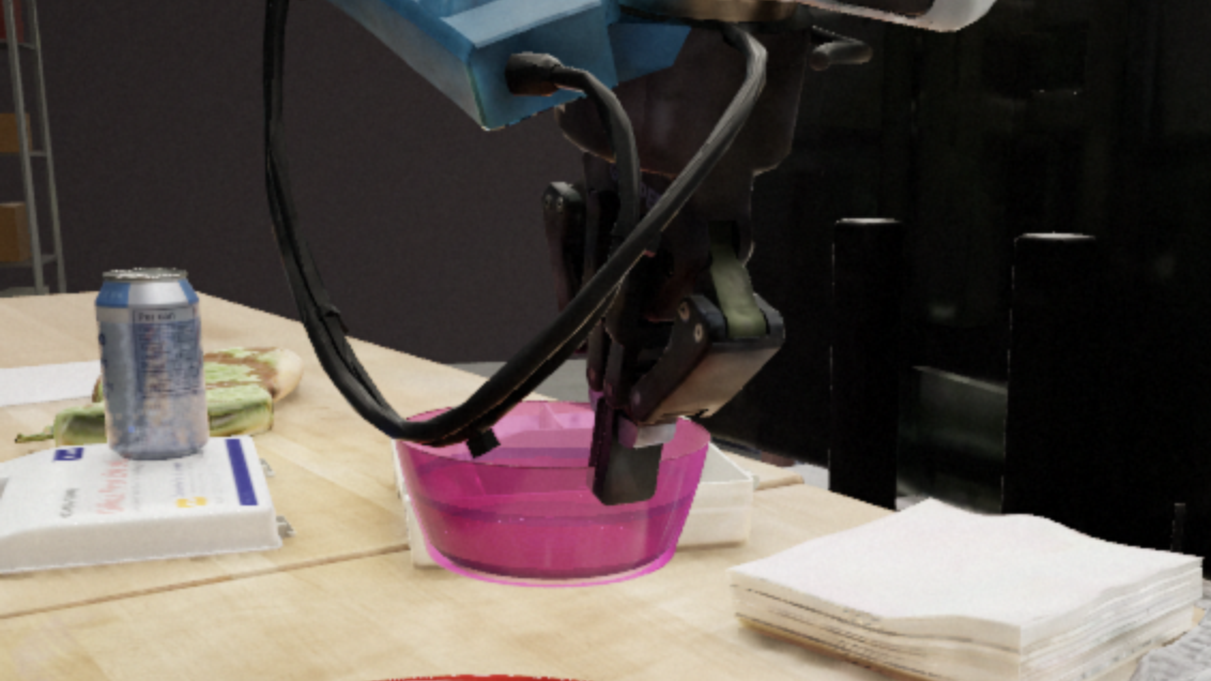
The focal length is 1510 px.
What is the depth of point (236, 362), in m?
1.359
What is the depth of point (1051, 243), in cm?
135.4
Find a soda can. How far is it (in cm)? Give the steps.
Pixel: (146, 350)
Endpoints: (144, 269), (158, 459)
Span in pixels = sqrt((158 - 144)**2 + (459 - 269)**2) = 191 px
Actual span ~ 12.8 cm
Depth = focal length * actual span / span in pixels = 1510 * 12.8 / 191 = 101.2 cm
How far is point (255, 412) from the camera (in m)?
1.206
